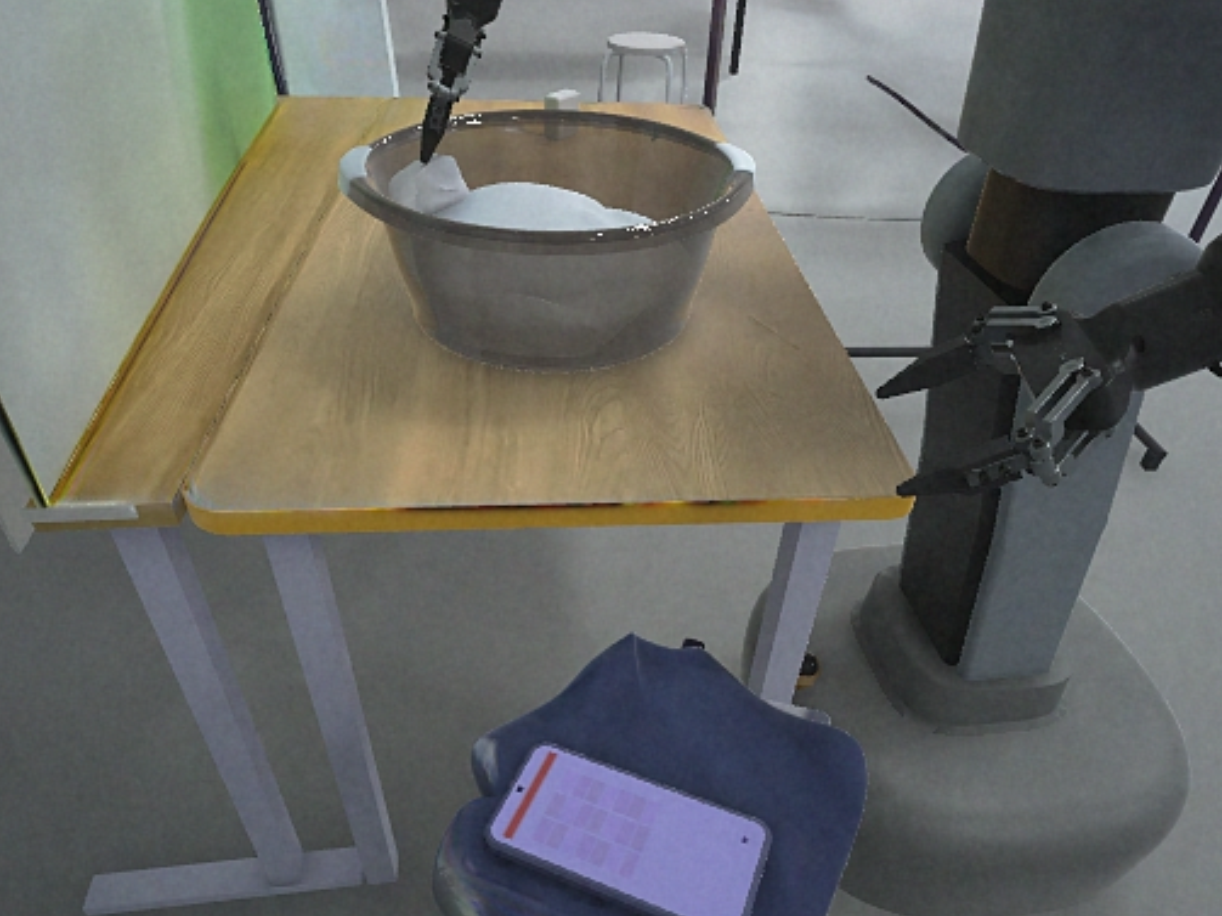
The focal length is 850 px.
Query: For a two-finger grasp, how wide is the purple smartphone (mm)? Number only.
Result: 78
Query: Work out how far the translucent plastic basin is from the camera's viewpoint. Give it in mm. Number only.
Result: 763
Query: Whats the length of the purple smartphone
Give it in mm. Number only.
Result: 160
